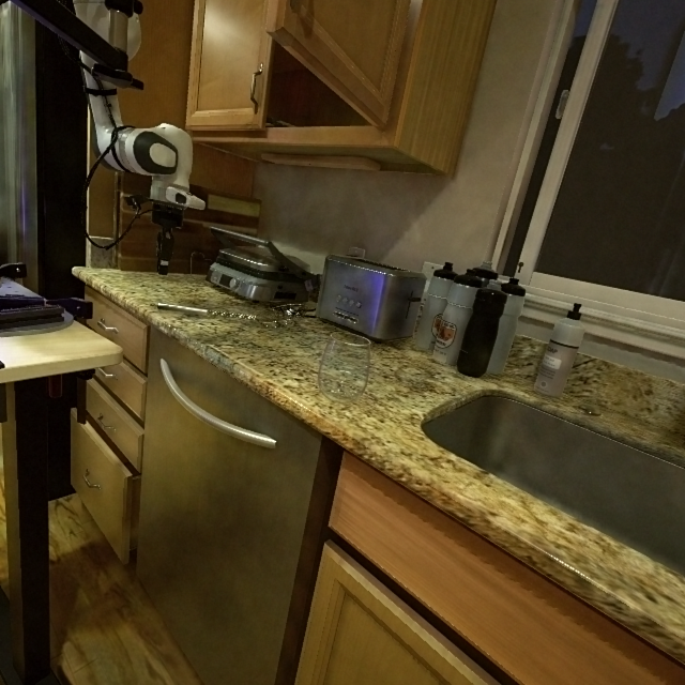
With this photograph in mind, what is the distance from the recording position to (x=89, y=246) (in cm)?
130.3

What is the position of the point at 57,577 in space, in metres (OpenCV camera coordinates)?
(-0.869, 0.716, 1.219)

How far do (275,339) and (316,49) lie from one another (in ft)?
1.83

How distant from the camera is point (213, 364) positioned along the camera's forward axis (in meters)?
0.79

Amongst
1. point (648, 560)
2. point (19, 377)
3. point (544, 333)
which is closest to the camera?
point (648, 560)

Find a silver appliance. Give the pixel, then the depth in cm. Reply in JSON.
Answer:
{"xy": [232, 271], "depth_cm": 130.1}

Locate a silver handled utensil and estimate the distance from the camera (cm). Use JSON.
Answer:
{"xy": [163, 307], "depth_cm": 98.1}

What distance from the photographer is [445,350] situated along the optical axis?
97.6 cm

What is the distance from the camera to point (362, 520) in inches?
23.49

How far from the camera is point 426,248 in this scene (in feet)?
3.88

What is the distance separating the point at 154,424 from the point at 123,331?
0.30 meters

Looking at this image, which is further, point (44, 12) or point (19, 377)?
point (19, 377)

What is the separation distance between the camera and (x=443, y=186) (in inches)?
44.60

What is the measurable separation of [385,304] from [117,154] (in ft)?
2.32

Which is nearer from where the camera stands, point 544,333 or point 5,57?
point 544,333

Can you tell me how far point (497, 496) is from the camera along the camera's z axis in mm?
484

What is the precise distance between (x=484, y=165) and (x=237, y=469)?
959mm

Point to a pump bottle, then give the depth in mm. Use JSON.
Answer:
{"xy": [566, 354], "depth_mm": 865}

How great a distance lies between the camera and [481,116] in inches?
41.30

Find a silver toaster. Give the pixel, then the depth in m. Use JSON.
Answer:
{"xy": [389, 315], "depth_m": 1.026}

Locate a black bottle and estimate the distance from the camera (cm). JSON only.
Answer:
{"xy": [467, 360], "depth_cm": 92.2}

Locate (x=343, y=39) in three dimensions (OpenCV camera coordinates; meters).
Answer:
(0.001, -0.501, 0.660)
